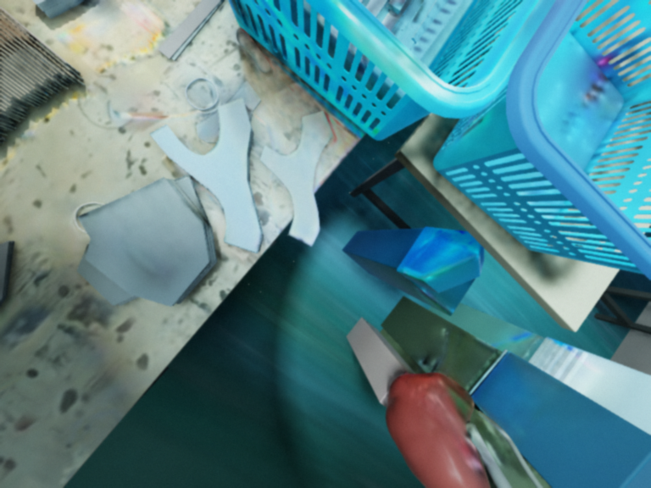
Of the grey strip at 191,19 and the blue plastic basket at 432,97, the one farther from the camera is the grey strip.
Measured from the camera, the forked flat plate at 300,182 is 335 mm away.
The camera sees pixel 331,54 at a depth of 264 mm.
